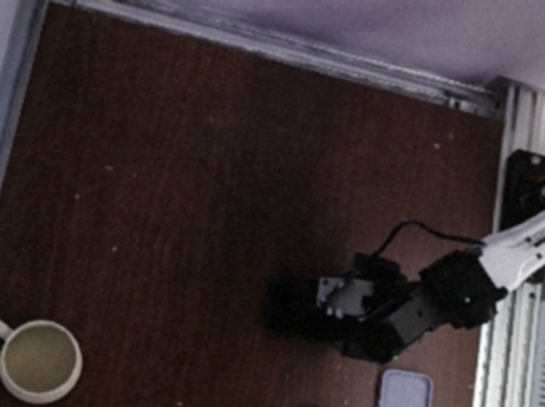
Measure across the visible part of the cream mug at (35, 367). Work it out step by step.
Physical span ≈ 10.8 cm
Edge pixels: (35, 321), (35, 403)
Apparent span = 403 - 321 = 82 px
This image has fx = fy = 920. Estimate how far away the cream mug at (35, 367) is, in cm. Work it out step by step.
Depth = focal length × physical span / apparent span = 920 × 10.8 / 82 = 121.2 cm
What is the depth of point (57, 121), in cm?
125.9
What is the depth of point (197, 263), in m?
1.266
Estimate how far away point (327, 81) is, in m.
1.372
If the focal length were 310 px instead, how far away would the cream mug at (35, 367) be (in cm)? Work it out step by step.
Depth = focal length × physical span / apparent span = 310 × 10.8 / 82 = 40.8 cm
